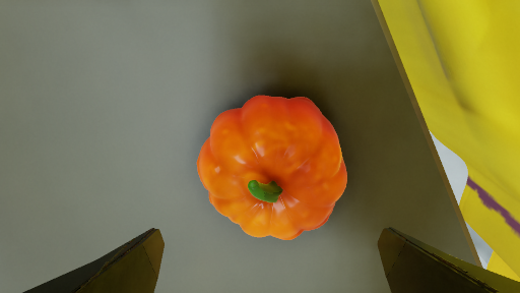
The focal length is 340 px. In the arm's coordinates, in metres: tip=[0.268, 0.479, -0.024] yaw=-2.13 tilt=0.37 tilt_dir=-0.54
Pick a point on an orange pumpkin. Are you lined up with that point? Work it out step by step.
Orange pumpkin: pixel (278, 166)
Spot straight below the gripper: (269, 175)
Gap right in the picture ~ 0.004 m
Gap up in the picture ~ 0.006 m
Picture right, in the arm's axes = (cos(yaw), sin(yaw)) = (cos(-2.13), sin(-2.13)) = (-0.531, -0.848)
Picture up, in the arm's axes = (-sin(yaw), cos(yaw)) = (0.848, -0.531)
Move = gap right * picture right + gap up * picture up = 0.004 * (-0.531, -0.848) + 0.006 * (0.848, -0.531) = (0.003, -0.007) m
Goal = tip + move = (0.268, 0.479) + (0.003, -0.007) = (0.271, 0.472) m
Distance to move = sqrt(0.003**2 + (-0.007)**2) = 0.008 m
Lined up (within 0.02 m)? 0.008 < 0.02, so yes
